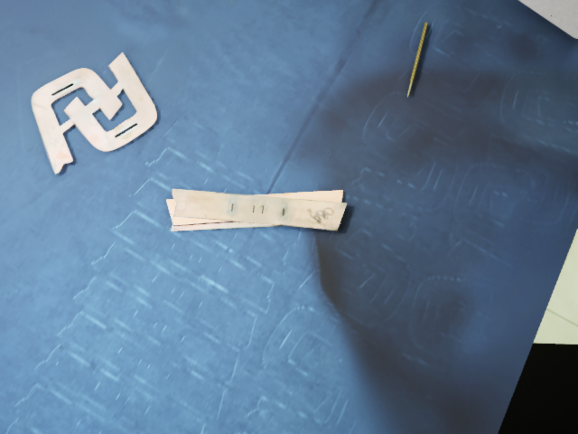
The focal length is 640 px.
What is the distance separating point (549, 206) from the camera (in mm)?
740

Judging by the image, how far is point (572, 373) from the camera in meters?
1.19

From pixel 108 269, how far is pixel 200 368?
0.15 m

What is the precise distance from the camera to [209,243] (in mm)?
712

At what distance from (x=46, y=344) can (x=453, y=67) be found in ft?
1.85

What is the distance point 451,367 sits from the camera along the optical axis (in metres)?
0.69

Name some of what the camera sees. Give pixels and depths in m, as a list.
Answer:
- light tan strip [334,193]: 0.729 m
- pale beige strip [201,227]: 0.714 m
- pale interlocked template [78,117]: 0.738 m

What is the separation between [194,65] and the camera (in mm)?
763

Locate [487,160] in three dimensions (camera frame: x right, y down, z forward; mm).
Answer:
(232, -66, 750)

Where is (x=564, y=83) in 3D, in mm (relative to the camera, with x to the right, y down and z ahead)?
(334, -161, 778)

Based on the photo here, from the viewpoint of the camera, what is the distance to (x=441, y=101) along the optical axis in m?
0.77

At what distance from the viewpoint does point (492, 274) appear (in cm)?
71.8

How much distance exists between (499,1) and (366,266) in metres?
0.38

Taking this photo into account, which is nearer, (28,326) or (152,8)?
(28,326)

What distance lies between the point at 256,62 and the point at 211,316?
303 millimetres

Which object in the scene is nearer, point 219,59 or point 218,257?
point 218,257

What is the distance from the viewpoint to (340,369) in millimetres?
686
